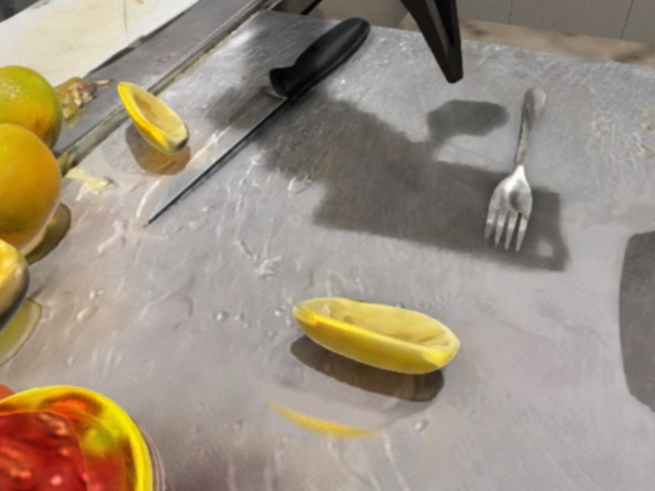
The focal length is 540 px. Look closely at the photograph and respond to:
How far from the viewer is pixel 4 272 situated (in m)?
0.267

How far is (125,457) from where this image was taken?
0.160 m

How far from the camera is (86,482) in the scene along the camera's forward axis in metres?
0.160

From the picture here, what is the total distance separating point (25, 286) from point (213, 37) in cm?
33.3

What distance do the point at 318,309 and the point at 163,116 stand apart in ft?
0.738

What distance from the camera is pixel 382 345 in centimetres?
22.6

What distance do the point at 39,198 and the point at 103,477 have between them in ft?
0.647

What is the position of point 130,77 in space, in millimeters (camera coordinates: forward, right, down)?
(517, -184, -158)

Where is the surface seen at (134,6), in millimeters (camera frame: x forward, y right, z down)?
(678, -237, -295)

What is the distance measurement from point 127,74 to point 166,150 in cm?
20.2

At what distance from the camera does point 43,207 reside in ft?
1.031

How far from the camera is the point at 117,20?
0.661 meters

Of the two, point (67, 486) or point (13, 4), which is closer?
point (67, 486)

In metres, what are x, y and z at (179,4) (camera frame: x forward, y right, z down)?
(0.677, -0.182, -0.300)

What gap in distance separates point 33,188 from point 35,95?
3.17 inches

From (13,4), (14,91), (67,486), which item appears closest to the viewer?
(67,486)

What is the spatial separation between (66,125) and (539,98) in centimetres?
38.7

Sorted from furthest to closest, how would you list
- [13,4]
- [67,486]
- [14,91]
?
1. [13,4]
2. [14,91]
3. [67,486]

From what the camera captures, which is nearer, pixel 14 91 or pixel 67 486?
pixel 67 486

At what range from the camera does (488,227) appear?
0.310 m

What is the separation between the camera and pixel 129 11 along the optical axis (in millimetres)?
671

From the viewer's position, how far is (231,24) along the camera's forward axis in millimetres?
541
